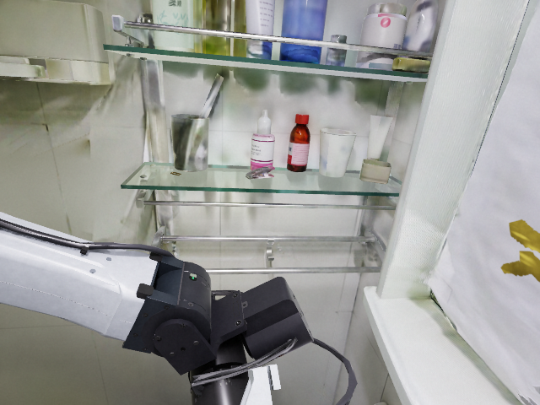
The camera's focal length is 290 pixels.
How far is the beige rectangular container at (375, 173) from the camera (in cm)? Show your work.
Real span ≈ 4.9 cm
Opposite edges: (361, 169), (389, 173)
Apparent span = √((389 - 361)² + (173 - 169)²) = 28 px
Distance from the camera = focal length · real span / apparent span = 290 · 4.9 / 28 = 50.8 cm
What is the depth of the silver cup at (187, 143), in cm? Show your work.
Real span ≈ 6.0 cm
Opposite edges: (172, 143), (208, 143)
Apparent span = 208 - 172 = 36 px
Distance from the camera = focal length · real span / apparent span = 290 · 6.0 / 36 = 48.3 cm
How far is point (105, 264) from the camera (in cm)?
23.4
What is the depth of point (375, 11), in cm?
41.8
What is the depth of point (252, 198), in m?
0.616
